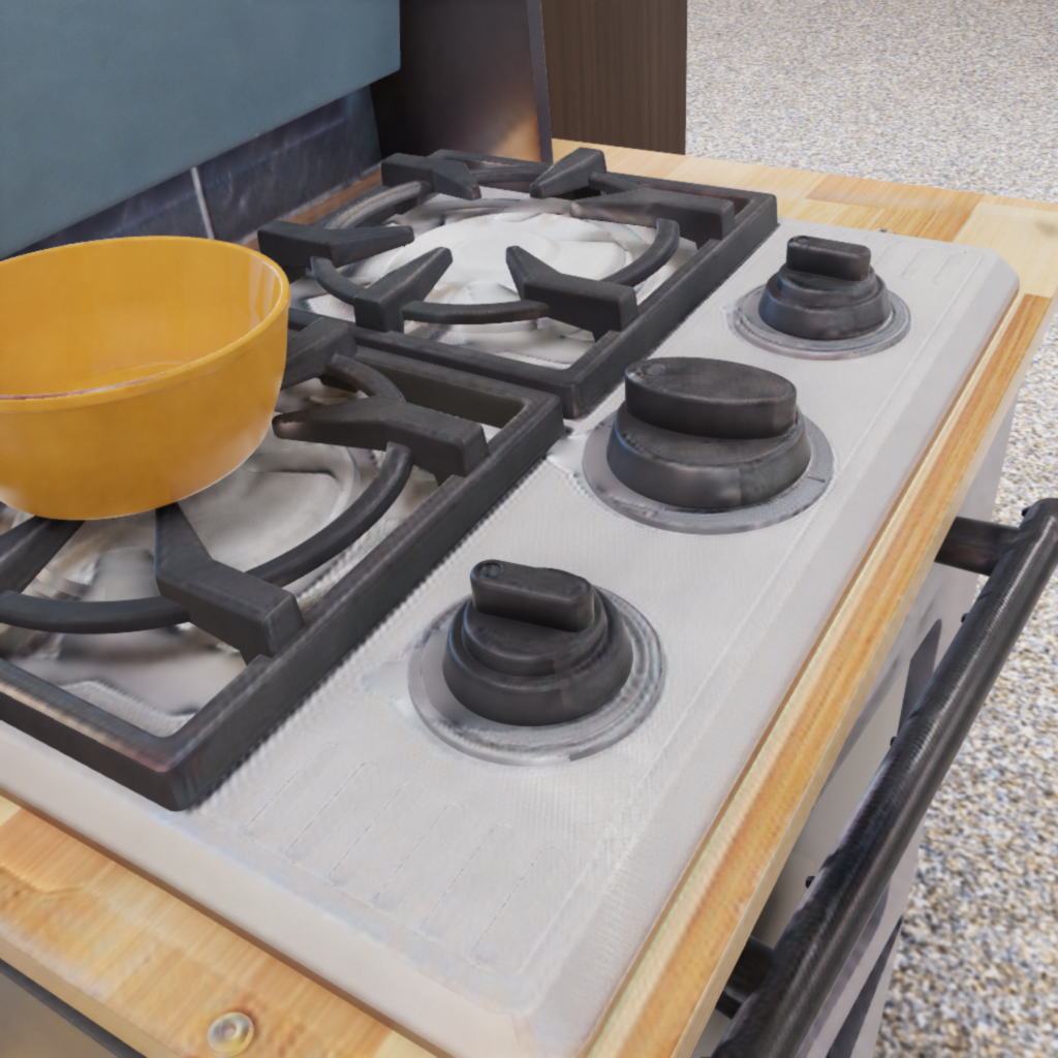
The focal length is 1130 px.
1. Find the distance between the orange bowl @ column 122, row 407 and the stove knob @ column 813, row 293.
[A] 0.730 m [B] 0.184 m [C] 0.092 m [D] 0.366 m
[B]
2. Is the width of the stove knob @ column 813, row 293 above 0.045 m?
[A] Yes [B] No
[B]
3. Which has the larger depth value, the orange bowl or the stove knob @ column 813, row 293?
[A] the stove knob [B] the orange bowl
[A]
